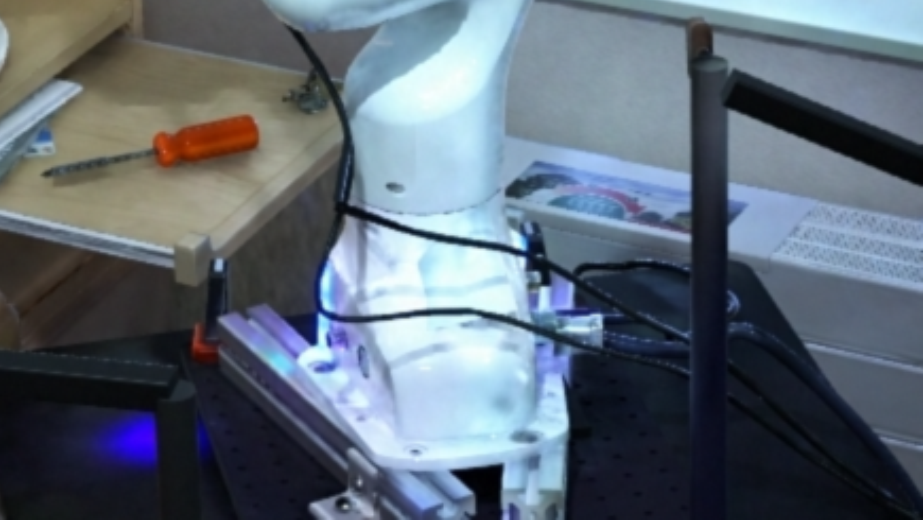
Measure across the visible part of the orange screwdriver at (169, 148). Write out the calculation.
True span ≈ 19.0 cm
Endpoints: (40, 176), (258, 130)
Apparent span = √((258 − 40)² + (176 − 130)²) = 223 px
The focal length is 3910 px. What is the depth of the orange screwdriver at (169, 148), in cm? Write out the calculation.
Distance from the camera = focal length × true span / apparent span = 3910 × 19.0 / 223 = 333.1 cm
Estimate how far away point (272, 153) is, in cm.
329.1
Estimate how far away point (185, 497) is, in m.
2.144
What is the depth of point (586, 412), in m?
2.759
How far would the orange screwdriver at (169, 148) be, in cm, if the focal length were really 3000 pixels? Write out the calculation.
Distance from the camera = focal length × true span / apparent span = 3000 × 19.0 / 223 = 255.6 cm
